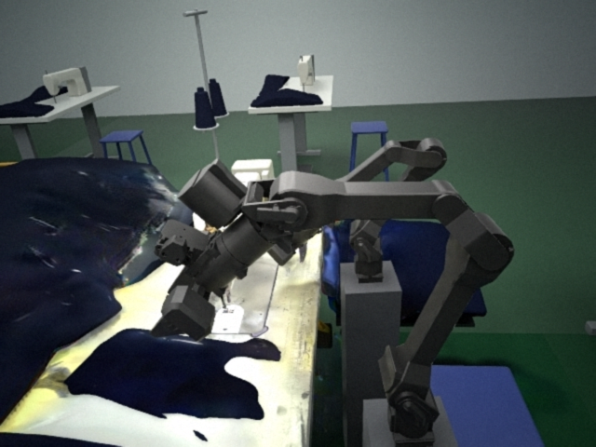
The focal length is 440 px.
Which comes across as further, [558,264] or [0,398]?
[558,264]

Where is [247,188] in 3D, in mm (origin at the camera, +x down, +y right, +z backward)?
(-43, -62, -542)

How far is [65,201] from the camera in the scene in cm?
144.6

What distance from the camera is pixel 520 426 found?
103.2 cm

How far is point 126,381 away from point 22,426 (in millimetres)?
183

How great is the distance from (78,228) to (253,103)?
193.2cm

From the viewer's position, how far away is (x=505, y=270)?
2334 millimetres

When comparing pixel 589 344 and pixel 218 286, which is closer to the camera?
pixel 218 286

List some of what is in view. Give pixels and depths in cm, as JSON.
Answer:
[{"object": "sewing machine slide plate", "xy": [233, 326], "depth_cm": 100.3}]

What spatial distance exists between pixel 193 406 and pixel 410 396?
0.397m

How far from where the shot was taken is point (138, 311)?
3.521 feet

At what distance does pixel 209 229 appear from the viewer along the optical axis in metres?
0.932

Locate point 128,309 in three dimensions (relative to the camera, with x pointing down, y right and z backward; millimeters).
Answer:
(212, -418, -1082)

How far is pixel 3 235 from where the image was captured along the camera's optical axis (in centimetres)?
120.5

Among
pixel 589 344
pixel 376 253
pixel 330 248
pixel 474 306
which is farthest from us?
pixel 589 344

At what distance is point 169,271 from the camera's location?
1225 millimetres

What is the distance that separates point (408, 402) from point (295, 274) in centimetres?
57.0

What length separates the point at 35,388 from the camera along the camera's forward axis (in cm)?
87.3
